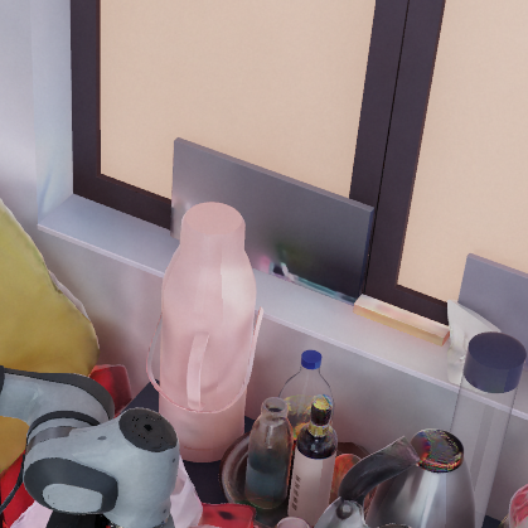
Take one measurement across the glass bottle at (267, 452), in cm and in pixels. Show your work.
Physical size ≈ 6.7 cm
Opposite edges: (248, 450), (290, 455)
Size in pixels = √((290 - 248)² + (455 - 450)²) = 42 px
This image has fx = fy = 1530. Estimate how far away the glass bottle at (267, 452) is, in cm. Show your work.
Distance = focal length · physical size / size in pixels = 1530 · 6.7 / 42 = 244.1 cm
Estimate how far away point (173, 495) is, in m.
2.304
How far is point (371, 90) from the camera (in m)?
2.235
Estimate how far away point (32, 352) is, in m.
2.486
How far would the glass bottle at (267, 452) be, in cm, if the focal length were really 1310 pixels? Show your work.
Distance = focal length · physical size / size in pixels = 1310 · 6.7 / 42 = 209.0 cm
